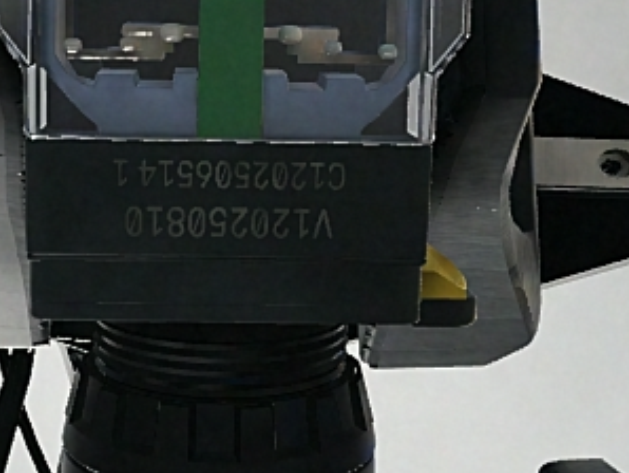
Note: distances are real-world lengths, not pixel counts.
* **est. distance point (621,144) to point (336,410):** 3.4 inches.
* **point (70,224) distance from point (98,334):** 0.6 inches.
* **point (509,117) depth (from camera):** 4.3 inches.
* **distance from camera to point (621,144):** 7.2 inches.
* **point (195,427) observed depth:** 4.2 inches.
